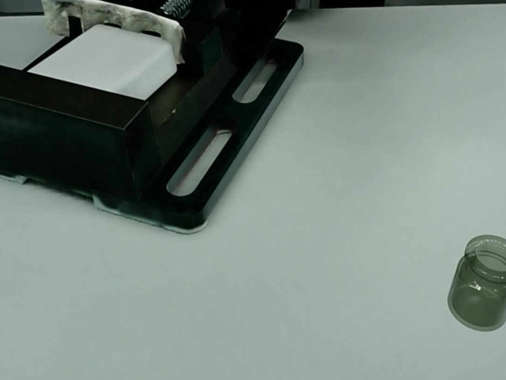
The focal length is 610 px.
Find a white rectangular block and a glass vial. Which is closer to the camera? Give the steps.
White rectangular block: pixel (142, 72), depth ≈ 27.3 cm
Glass vial: pixel (492, 257), depth ≈ 21.9 cm
Comparison: 21.9 < 27.3
Answer: glass vial
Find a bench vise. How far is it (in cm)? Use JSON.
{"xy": [96, 159], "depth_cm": 24.9}
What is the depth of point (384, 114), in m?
0.321
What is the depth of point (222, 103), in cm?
31.1
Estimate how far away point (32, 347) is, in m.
0.211
